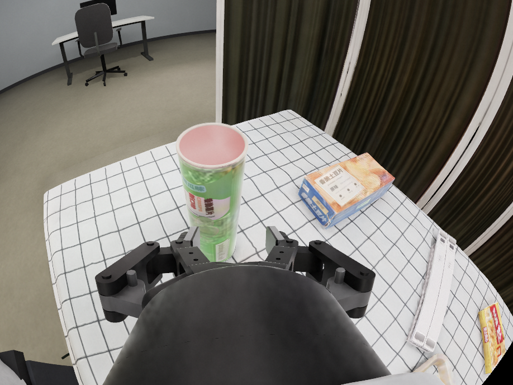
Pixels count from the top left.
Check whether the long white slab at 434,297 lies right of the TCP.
Yep.
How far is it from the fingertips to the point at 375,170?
Approx. 38.5 centimeters.
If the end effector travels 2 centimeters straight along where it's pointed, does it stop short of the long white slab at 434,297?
Yep.
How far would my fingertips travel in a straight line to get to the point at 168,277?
Approx. 18.5 centimeters.
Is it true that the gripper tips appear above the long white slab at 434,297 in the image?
Yep.
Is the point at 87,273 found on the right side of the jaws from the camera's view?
Nope.
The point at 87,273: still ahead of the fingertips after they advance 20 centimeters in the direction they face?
Nope.
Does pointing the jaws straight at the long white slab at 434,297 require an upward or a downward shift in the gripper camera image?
Down.
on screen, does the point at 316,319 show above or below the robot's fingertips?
Below.
